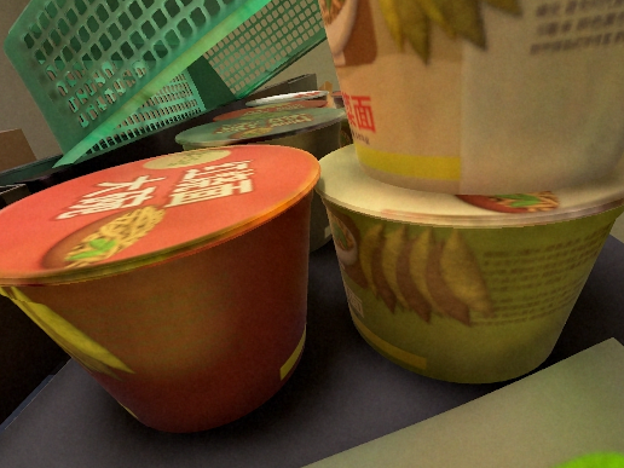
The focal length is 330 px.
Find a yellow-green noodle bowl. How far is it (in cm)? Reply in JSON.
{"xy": [460, 281], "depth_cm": 12.0}
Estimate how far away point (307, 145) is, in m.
0.230
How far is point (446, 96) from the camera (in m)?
0.104
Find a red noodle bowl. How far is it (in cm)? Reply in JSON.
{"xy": [130, 306], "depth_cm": 9.9}
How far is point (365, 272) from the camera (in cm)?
14.7
